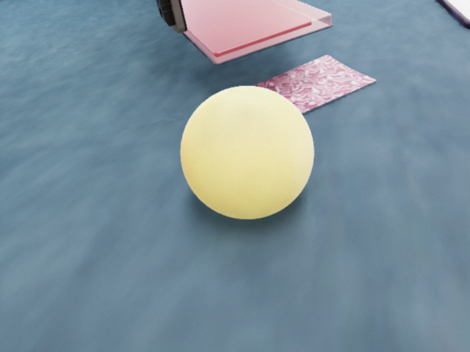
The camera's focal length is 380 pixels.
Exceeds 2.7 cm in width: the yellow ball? Yes
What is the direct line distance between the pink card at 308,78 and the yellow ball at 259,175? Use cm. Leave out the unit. 16.2
